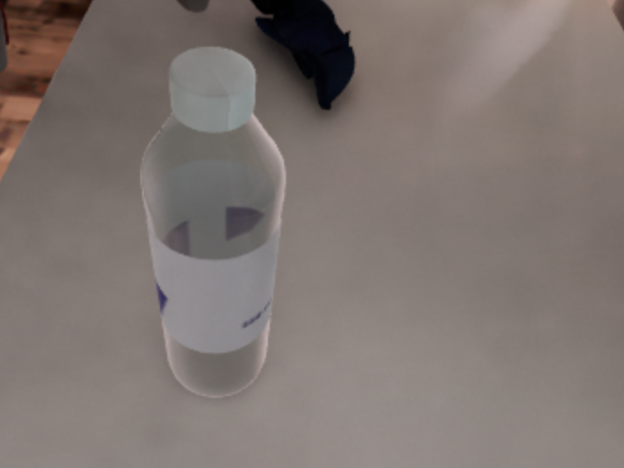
Measure how much further back the clear water bottle at (218, 353) is relative to the spot at (202, 269).

Something like 2.3in.

Quick one: depth of the dark blue cloth at (319, 42)?

Roughly 21.5in.

From the camera, how far is the spot at (214, 297)?

The camera is 10.6in from the spot at (214, 297).

